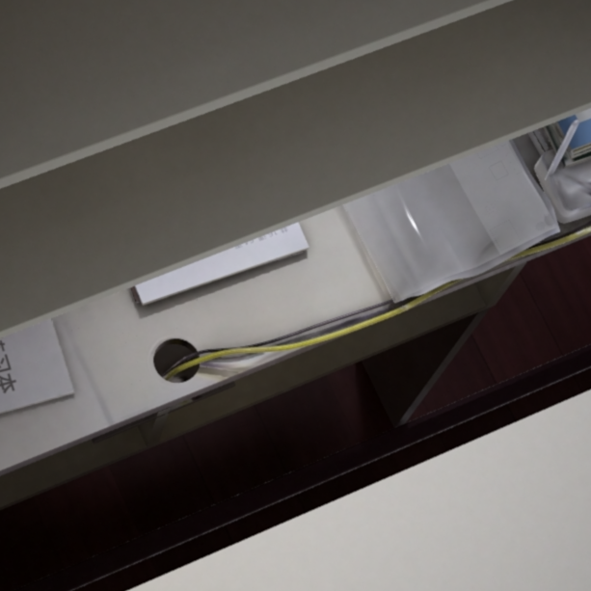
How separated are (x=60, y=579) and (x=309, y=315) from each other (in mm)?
788

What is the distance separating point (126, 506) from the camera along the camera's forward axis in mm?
3049

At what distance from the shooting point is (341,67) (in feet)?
6.133

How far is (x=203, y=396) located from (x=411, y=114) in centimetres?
62.7

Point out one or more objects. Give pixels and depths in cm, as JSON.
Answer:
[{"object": "yellow cable", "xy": [289, 348], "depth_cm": 235.6}]

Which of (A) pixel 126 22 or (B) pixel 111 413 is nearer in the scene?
(A) pixel 126 22

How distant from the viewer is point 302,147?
1.836 metres

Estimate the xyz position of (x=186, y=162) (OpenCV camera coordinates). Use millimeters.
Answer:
(-96, -118, 1814)

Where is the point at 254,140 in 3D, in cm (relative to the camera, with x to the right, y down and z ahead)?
(-3.7, -13.9, 183.1)

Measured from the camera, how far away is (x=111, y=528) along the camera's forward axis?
3.034m

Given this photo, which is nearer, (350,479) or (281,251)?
(281,251)

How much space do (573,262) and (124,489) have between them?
0.815 metres

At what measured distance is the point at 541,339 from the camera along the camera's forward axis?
324.3cm

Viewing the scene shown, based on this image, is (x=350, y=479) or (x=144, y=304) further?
(x=350, y=479)

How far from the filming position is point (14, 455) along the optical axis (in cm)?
228.8

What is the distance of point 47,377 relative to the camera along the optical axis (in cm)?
231.9

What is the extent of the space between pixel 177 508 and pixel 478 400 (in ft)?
1.636

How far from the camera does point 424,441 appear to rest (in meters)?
3.156
